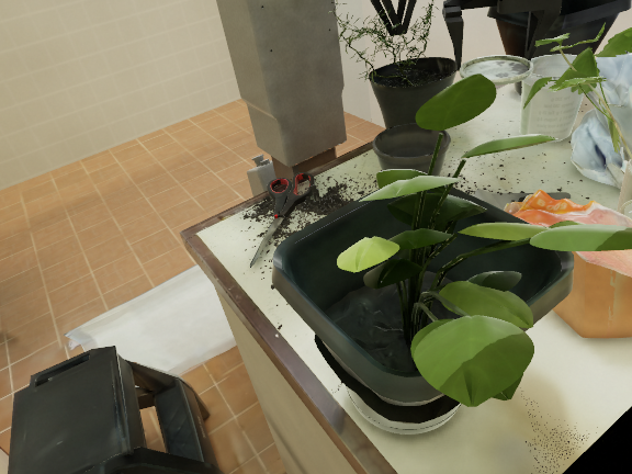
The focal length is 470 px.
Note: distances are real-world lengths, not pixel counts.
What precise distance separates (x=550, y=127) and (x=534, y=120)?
24 mm

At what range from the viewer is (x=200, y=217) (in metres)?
2.412

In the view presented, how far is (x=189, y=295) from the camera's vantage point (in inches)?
76.22

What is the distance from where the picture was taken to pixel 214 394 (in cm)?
154.4

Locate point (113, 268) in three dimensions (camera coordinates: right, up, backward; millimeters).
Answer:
(-956, -147, -2178)

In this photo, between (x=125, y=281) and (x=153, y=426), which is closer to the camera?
(x=153, y=426)

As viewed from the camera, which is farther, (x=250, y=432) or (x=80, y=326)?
(x=80, y=326)

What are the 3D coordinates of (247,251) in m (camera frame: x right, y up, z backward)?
(-0.092, -0.020, -0.617)

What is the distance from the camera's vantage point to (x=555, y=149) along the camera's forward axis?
0.701 metres

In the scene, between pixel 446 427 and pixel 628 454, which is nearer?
pixel 446 427

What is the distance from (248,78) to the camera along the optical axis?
0.959m

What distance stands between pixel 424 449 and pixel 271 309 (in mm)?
221

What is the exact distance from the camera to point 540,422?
0.381m

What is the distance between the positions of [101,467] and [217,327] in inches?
32.79

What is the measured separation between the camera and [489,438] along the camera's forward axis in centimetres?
37.7

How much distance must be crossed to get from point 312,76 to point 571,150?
503mm

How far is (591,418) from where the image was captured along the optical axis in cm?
37.8
